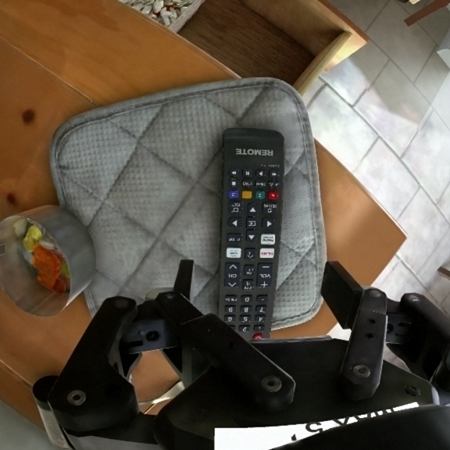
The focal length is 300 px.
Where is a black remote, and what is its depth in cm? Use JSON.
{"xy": [245, 310], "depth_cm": 21.9}
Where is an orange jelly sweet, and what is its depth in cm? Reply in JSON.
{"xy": [51, 263], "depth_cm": 23.4}
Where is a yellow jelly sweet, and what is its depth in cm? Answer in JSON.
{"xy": [35, 234], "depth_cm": 22.5}
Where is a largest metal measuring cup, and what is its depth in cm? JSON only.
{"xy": [80, 241], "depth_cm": 21.3}
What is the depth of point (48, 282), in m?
0.240
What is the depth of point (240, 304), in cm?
22.0
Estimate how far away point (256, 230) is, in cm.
20.7
